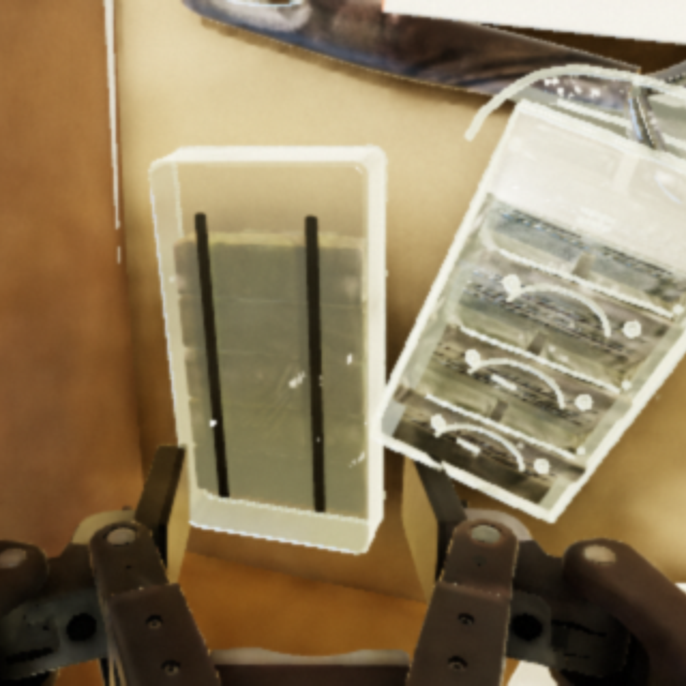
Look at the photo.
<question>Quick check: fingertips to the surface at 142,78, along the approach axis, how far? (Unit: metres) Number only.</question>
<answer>0.015</answer>
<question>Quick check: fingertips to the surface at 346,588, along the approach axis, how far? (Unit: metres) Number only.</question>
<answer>0.008</answer>
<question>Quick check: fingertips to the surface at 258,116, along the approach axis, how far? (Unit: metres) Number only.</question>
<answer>0.006</answer>
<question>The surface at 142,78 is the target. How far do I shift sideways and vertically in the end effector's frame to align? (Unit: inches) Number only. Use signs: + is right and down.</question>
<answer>[-1.4, -3.7]</answer>
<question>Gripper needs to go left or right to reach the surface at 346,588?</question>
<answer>right</answer>
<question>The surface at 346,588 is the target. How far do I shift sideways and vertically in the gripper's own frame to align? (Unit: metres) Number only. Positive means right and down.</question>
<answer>[0.015, 0.039]</answer>
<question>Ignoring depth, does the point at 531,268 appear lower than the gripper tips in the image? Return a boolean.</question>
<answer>false</answer>
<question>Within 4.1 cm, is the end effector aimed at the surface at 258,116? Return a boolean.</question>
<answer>false</answer>
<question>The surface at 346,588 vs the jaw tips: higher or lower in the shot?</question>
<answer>lower</answer>
